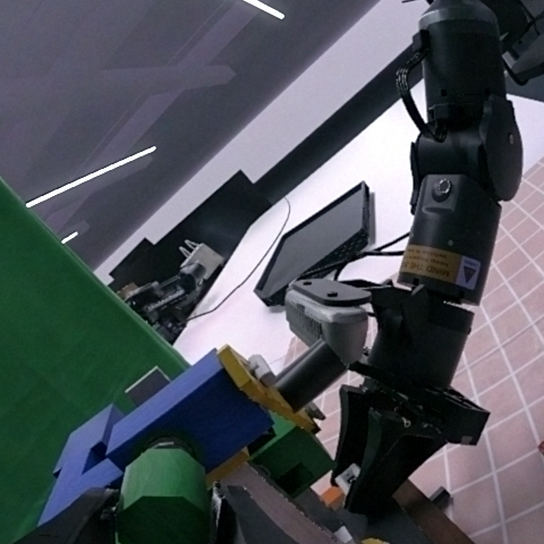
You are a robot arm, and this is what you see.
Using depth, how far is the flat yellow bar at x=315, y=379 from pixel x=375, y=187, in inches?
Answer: 47.4 inches
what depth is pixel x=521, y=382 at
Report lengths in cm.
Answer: 34.5 centimetres
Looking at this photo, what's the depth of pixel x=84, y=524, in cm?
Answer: 6.7 centimetres
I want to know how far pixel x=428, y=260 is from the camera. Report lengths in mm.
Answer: 245 millimetres
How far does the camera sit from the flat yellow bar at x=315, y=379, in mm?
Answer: 151 millimetres
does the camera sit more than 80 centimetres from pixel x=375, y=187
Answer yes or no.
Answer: Yes
